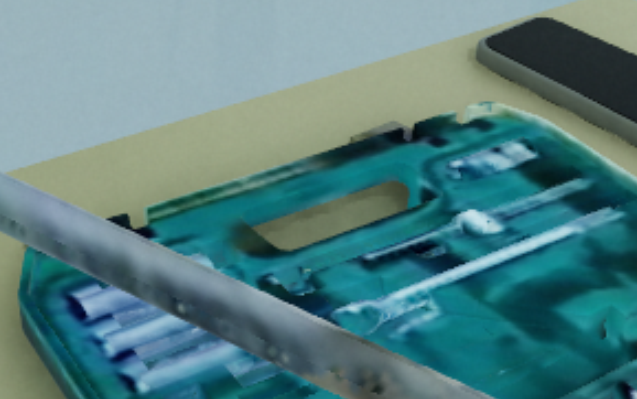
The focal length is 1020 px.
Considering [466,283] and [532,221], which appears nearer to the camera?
[466,283]

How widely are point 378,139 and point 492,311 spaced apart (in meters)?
0.10

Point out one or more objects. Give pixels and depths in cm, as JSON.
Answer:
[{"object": "black phone", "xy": [576, 84], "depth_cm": 52.5}]

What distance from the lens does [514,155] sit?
1.445 ft

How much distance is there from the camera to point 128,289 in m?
0.10

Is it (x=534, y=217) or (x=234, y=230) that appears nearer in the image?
(x=234, y=230)

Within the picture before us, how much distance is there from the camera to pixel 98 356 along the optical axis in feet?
1.06

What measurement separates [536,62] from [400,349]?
9.37 inches

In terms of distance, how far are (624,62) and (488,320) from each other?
0.23 metres

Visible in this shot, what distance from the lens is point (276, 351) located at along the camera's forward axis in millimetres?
95

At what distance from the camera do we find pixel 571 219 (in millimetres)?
419

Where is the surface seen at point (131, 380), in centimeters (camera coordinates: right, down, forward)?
(-5.9, 5.7, 31.5)

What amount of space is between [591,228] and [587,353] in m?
0.06

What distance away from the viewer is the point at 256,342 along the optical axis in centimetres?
9.5

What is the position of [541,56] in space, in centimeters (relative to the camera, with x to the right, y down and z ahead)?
(11.4, -7.3, 54.7)

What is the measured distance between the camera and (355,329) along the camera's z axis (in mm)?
349

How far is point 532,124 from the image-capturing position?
1.532ft
